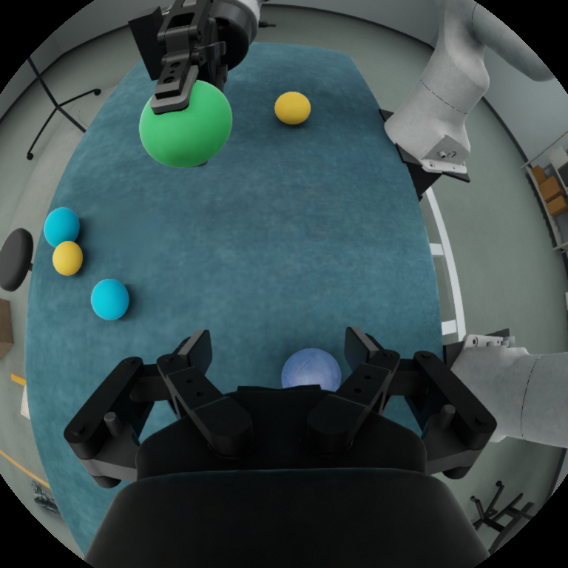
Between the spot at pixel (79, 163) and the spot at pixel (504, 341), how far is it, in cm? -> 80.5 centimetres
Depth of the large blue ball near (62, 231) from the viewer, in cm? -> 22.2 centimetres or so.
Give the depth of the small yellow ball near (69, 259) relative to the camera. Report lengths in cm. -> Close to 22.3 centimetres.
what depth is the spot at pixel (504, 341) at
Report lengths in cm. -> Depth: 23.0 centimetres.
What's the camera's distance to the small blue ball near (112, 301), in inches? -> I'd estimate 8.5 inches.
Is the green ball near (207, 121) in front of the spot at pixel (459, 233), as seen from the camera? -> yes
